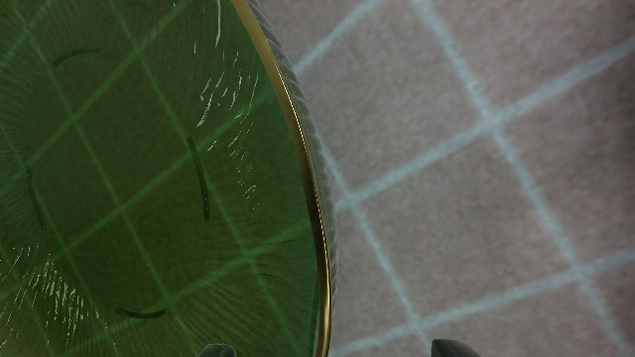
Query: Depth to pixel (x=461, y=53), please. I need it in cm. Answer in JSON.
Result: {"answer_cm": 14.0}
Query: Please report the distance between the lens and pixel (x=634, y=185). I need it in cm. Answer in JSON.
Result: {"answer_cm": 12.8}
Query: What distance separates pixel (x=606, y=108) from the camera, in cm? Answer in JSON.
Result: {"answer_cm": 12.7}
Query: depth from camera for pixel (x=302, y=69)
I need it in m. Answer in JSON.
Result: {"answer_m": 0.168}
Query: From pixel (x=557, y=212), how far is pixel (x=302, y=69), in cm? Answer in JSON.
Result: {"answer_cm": 7.7}
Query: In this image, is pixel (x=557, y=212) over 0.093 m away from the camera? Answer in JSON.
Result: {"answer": true}
